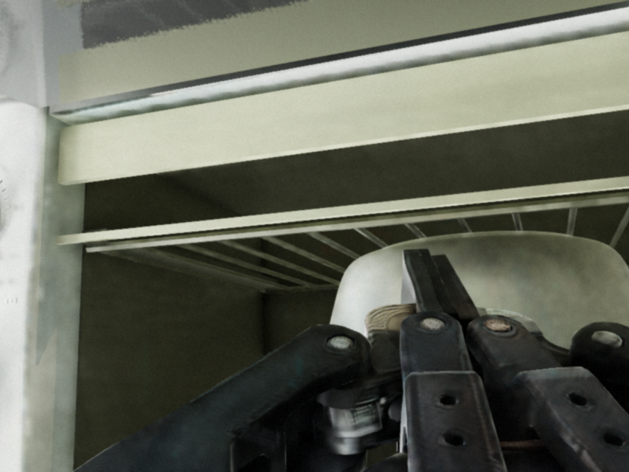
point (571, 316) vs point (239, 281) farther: point (239, 281)
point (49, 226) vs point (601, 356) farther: point (49, 226)
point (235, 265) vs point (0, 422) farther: point (235, 265)
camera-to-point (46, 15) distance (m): 0.17
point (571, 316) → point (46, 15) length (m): 0.18
